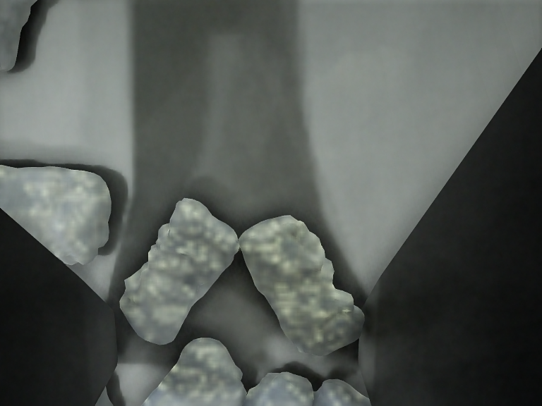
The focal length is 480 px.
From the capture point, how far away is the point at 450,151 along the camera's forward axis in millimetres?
86

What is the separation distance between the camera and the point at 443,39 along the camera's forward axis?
8.3 centimetres

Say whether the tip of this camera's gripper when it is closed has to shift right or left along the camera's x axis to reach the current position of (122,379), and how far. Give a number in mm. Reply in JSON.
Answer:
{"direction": "left", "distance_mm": 23}

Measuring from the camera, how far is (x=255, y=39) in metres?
0.083

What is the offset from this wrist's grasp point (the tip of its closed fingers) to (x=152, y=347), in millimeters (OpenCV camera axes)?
(-17, 3, 2)

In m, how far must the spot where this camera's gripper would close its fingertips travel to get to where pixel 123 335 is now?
0.023

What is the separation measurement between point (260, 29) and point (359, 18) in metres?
0.017

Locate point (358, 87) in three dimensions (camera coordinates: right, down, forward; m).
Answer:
(0.015, -0.020, 0.084)

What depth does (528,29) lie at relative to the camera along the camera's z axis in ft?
0.269

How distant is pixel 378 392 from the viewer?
77 millimetres

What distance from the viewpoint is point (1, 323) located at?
0.183 ft

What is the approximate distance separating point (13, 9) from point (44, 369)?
0.056 metres

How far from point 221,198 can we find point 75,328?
0.033 m

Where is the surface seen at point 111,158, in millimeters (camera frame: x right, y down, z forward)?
(-29, -8, 87)

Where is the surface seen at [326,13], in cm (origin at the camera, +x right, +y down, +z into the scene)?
(0.9, -3.3, 8.2)

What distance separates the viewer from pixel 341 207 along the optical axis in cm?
8.9

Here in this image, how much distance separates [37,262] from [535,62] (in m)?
0.060

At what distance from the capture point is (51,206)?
0.081m

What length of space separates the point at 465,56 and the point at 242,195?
0.046 metres

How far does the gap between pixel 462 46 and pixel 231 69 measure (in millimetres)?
40

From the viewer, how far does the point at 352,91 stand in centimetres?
8.5
